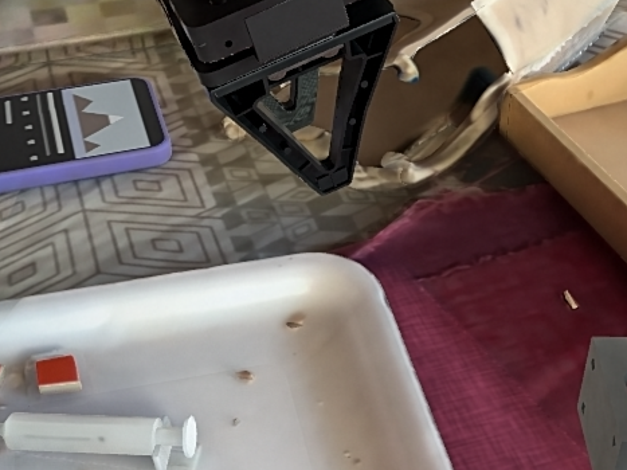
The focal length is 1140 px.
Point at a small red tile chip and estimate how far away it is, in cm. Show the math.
Location: (55, 373)
Opposite edges: (37, 379), (77, 372)
Size in the image = sqrt((77 - 37)^2 + (379 - 372)^2) = 41 px
Physical size ≈ 1.5 cm
Distance = focal length * physical size / size in the image = 1140 * 1.5 / 41 = 41.7 cm
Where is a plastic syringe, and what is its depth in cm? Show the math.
Location: (118, 435)
Opposite edges: (5, 443), (195, 446)
Size in the image = sqrt((195 - 5)^2 + (446 - 443)^2) = 190 px
Physical size ≈ 7.1 cm
Distance = focal length * physical size / size in the image = 1140 * 7.1 / 190 = 42.6 cm
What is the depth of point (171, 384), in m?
0.453
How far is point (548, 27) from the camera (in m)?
0.589
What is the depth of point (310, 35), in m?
0.354
